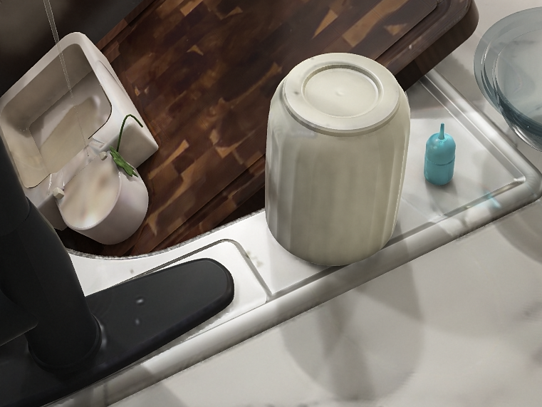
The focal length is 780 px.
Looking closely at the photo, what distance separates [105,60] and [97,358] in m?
0.421

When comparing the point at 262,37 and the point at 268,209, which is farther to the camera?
the point at 262,37

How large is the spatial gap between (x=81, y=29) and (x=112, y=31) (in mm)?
56

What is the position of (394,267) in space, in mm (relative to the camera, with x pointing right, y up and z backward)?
(96, -50, -606)

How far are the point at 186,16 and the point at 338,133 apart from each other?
15.53 inches

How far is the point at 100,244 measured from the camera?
78.9 centimetres

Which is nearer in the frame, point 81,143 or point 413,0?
point 413,0

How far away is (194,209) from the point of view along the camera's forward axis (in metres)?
0.747

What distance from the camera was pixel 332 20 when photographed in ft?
2.473

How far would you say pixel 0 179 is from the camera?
1.309ft

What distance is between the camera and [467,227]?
62.9cm

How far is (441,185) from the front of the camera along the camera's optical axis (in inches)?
25.97

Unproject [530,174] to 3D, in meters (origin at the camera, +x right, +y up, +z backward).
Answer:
(0.222, 0.025, -0.663)

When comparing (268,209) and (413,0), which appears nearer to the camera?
(268,209)

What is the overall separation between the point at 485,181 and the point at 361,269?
146 mm

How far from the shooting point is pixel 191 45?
82.6cm

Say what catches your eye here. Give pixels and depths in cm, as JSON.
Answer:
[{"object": "green herb sprig", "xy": [127, 167], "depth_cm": 76.0}, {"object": "small teal-blue bottle", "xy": [433, 169], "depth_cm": 64.4}]

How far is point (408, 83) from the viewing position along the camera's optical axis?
28.25 inches
